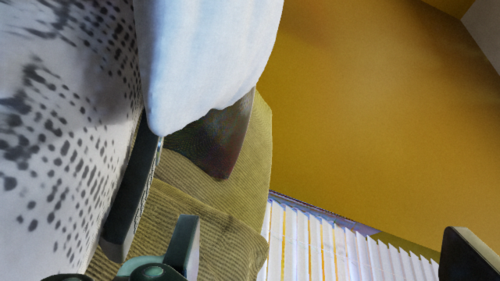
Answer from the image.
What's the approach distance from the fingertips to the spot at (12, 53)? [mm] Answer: Around 84 mm
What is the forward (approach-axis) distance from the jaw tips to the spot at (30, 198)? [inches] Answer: Around 1.3 in
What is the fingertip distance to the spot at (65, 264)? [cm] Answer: Around 13.4 cm
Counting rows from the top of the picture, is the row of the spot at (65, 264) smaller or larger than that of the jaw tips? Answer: Larger
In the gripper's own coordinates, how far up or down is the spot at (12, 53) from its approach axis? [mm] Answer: 61 mm up
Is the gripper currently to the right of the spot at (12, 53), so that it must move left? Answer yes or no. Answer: Yes
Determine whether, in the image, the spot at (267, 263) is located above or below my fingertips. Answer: Below
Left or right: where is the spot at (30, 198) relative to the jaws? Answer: Left
